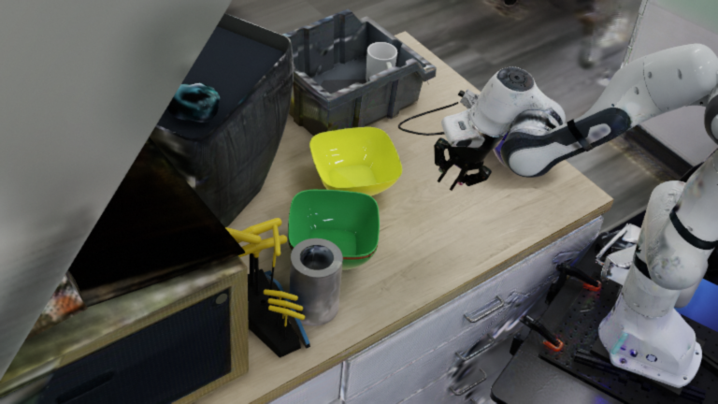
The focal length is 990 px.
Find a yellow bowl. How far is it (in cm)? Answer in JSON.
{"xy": [350, 155], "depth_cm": 241.9}
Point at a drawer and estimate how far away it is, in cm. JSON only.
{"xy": [437, 358], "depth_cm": 233.5}
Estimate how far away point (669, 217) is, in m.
1.88
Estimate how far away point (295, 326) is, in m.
2.05
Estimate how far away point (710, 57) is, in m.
1.73
